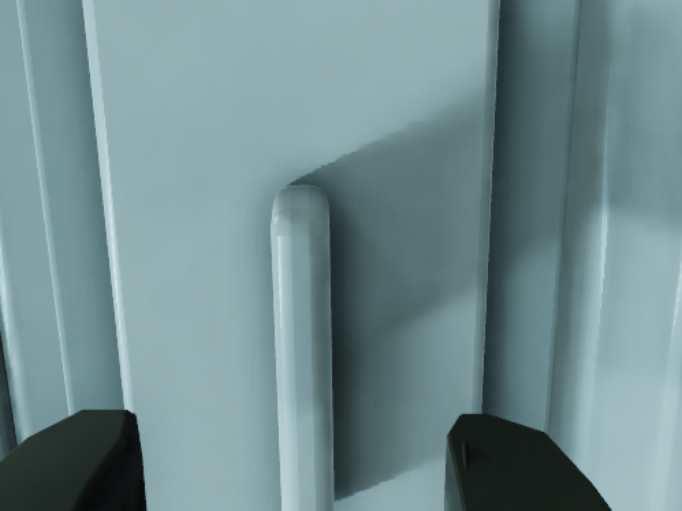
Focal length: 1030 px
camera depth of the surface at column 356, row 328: 136 millimeters.
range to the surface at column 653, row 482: 137 millimeters.
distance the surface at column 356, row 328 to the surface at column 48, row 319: 43 millimeters.
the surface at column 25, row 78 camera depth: 129 millimeters.
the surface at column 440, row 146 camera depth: 126 millimeters.
